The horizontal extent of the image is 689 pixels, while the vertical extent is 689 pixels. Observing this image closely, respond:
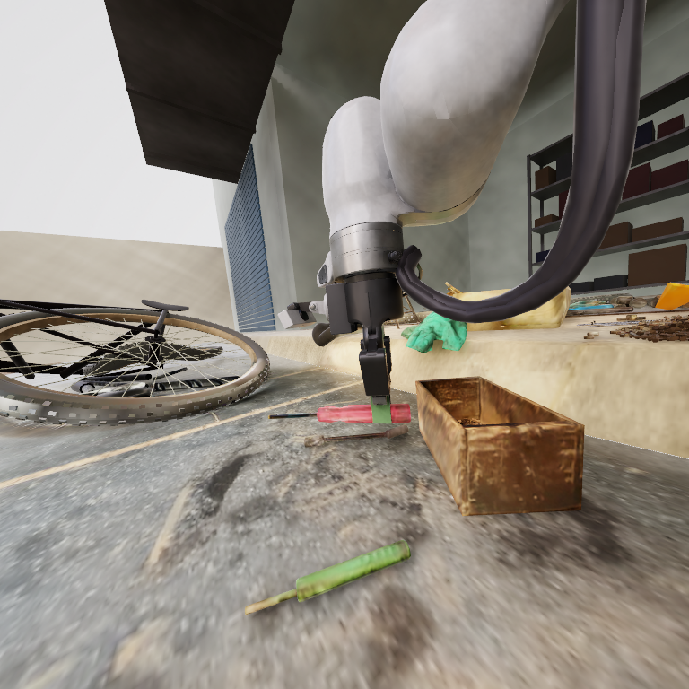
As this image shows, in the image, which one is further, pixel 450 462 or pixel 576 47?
pixel 450 462

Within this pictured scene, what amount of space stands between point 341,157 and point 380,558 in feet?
1.208

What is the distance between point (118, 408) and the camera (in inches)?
18.98

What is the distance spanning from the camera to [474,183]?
20.4cm

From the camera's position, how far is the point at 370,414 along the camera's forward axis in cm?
30.3

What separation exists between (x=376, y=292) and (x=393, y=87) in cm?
15.1

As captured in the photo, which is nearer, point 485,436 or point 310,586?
point 310,586

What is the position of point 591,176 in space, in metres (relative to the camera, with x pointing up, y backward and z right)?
(0.086, -0.121, 0.127)

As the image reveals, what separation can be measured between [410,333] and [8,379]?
2.842 ft

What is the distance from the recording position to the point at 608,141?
0.377 feet

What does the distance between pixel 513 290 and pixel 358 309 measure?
5.62 inches

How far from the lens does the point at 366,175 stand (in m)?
0.238

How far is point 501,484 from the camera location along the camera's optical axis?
22.7 cm

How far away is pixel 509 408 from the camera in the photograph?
31.4cm

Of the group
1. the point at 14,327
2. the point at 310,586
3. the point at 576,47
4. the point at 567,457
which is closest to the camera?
the point at 576,47

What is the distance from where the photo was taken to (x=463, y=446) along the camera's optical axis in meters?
0.226

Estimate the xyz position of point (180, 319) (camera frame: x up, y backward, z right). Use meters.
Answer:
(0.111, -1.057, -0.734)
